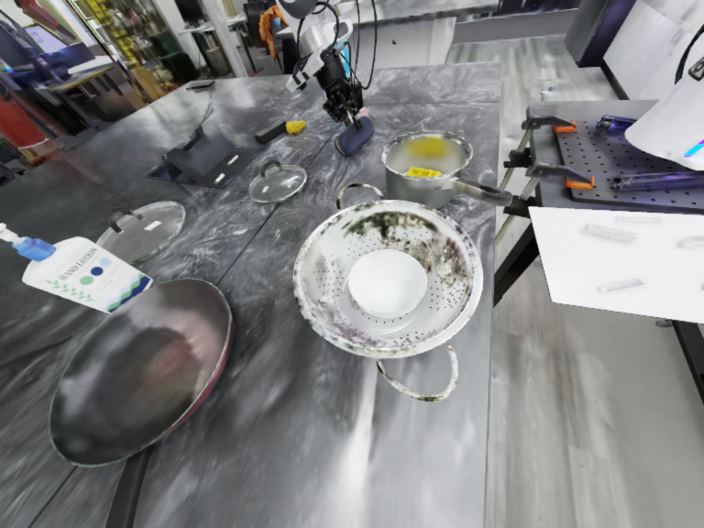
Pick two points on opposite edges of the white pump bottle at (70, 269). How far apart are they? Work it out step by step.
Actual size ~ 10.1 cm
Edges: (61, 296), (81, 237)
Size in the image = sqrt((81 - 61)**2 + (296 - 237)**2) = 62 px
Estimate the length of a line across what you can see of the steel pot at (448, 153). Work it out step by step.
Actual size ~ 16.0 cm
Edges: (445, 131), (447, 202)
Size in the image = sqrt((447 - 445)**2 + (202 - 131)**2) = 71 px
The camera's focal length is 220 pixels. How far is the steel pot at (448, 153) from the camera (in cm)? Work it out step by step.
Distance from the camera = focal length * actual size / size in the image = 220 * 16.0 / 71 = 49.6 cm
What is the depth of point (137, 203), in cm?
69.1
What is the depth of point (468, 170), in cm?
55.1
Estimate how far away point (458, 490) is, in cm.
24.7
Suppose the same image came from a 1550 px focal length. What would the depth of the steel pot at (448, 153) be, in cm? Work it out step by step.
Distance from the camera = focal length * actual size / size in the image = 1550 * 16.0 / 71 = 349.3 cm
